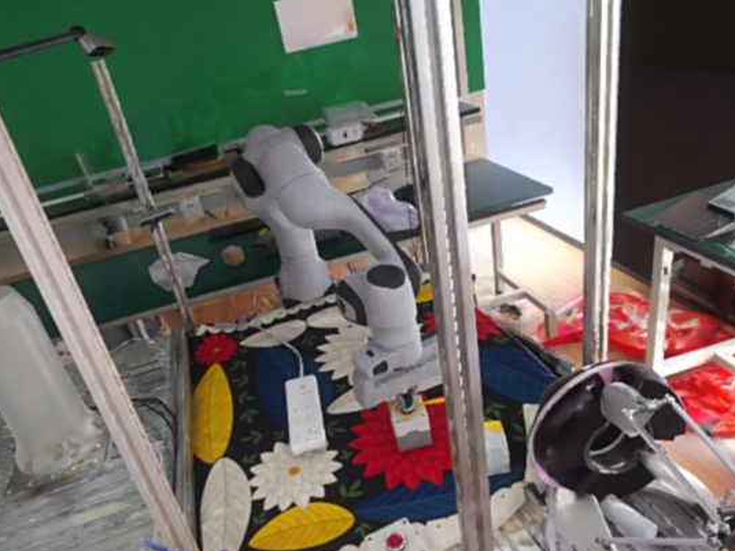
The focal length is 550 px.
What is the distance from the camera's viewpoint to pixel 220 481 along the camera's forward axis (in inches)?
43.85

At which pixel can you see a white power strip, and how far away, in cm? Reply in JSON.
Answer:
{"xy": [296, 398], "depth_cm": 126.2}

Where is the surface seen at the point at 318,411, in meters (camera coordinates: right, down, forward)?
(-0.109, 0.301, 1.209)

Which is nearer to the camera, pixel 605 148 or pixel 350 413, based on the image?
pixel 605 148

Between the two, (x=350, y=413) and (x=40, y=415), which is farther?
(x=350, y=413)

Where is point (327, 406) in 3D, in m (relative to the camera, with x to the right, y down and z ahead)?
(-0.095, 0.302, 1.266)

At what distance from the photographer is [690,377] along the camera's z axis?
85.58 inches

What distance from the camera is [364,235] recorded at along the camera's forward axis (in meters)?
1.113

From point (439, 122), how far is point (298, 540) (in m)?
0.815

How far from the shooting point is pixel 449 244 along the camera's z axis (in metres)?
0.475

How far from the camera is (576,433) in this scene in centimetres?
83.5

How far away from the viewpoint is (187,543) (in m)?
0.800

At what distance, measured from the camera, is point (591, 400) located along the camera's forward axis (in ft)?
2.679

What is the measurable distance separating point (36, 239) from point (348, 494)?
0.724 meters

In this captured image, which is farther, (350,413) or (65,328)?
(350,413)

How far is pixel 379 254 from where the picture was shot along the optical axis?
1111 millimetres

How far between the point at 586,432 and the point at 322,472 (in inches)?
20.26

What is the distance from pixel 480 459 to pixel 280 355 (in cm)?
96.4
